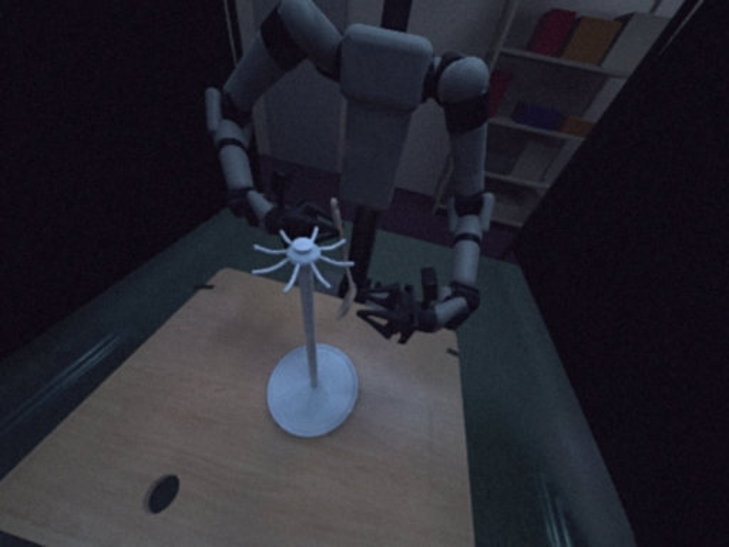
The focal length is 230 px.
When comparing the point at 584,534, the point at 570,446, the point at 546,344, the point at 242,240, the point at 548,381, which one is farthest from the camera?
the point at 242,240

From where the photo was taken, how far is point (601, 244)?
1.202 metres

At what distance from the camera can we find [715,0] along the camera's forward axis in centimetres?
97.0

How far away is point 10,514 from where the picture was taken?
35.8 cm

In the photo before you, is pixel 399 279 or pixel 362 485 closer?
pixel 362 485

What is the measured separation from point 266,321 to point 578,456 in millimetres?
1521

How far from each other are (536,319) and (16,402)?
272.2 cm

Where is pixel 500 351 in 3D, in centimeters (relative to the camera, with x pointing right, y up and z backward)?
(84.0, -47.9, -143.2)

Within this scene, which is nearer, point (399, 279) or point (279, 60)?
point (279, 60)

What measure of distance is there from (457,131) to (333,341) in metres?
0.592

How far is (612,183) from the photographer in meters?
1.227

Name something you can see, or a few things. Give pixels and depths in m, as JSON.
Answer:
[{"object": "white utensil stand", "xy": [302, 393], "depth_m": 0.534}]

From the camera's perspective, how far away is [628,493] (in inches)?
32.76

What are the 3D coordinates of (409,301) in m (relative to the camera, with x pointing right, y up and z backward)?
(0.082, -0.051, -0.426)

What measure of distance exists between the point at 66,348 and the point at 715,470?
7.938 feet

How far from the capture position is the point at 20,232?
834mm

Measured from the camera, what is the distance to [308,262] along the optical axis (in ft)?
0.848

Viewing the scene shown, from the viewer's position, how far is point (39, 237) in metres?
0.879
